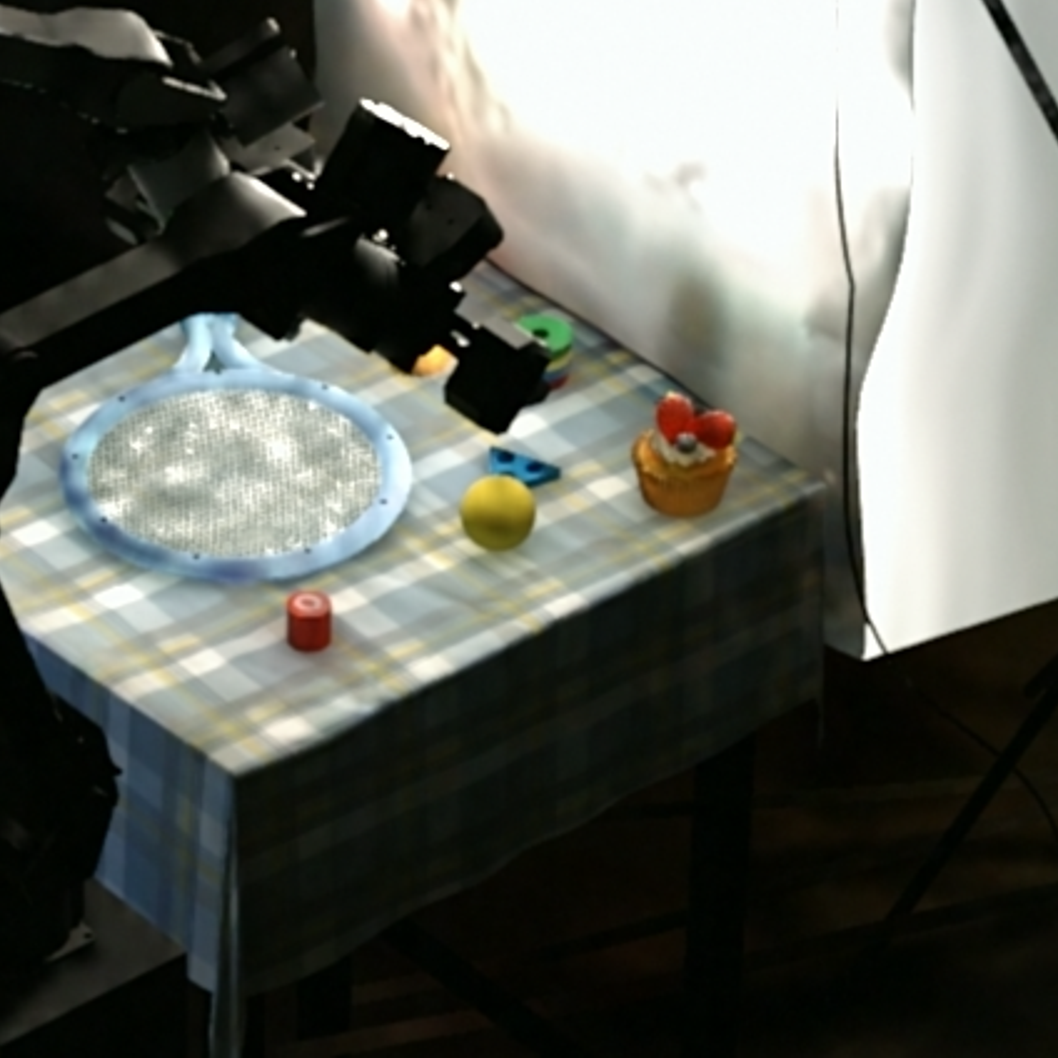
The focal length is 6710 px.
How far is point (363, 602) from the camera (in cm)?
431.4
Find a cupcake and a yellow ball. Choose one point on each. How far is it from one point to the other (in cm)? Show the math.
Cupcake: pixel (702, 465), depth ≈ 438.6 cm
Yellow ball: pixel (490, 517), depth ≈ 433.7 cm
Difference in the image plane ≈ 14.2 cm
Depth difference = 438.6 − 433.7 = 4.9 cm
Straight-line distance = √(difference in the image plane² + depth difference²) = √(14.2² + 4.9²) = 15.0 cm
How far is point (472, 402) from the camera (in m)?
3.95
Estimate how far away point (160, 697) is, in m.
4.22
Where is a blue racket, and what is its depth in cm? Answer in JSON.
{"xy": [335, 400], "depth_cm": 447.5}
